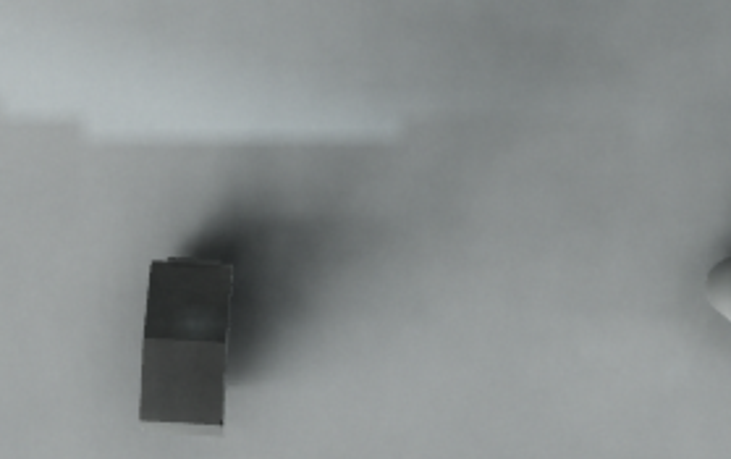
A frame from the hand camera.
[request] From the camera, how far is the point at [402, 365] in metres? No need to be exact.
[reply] 0.21 m
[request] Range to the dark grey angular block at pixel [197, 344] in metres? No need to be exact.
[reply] 0.18 m
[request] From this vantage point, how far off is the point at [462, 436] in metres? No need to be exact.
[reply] 0.21 m
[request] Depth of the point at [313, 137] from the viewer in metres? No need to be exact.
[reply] 0.20 m
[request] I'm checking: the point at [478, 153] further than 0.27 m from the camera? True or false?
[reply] false
